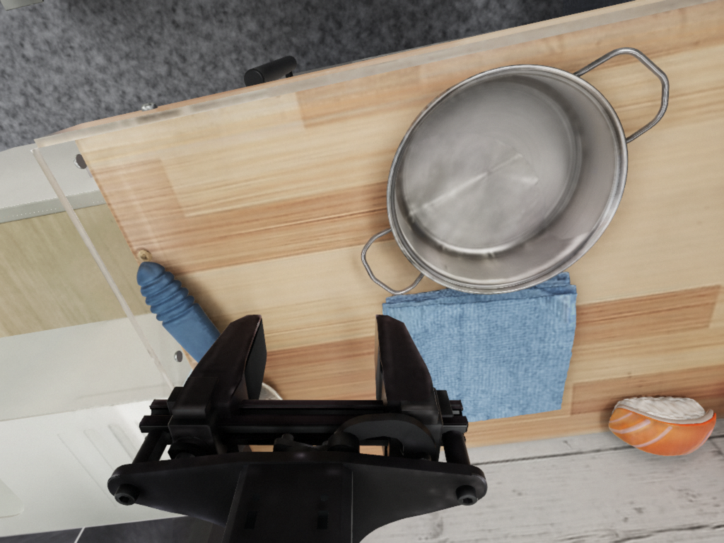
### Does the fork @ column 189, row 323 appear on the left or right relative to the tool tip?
left

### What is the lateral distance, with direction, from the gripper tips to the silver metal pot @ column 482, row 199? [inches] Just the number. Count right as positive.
+3.0

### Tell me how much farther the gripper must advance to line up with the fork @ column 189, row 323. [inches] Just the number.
1.9

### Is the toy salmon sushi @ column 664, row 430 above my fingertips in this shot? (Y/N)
N

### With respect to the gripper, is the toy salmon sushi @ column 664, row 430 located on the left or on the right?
right

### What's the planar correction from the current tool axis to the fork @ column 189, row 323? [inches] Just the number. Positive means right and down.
-3.0, +1.2

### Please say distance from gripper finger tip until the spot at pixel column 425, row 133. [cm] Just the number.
10.2

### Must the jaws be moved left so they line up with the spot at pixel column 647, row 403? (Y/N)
N

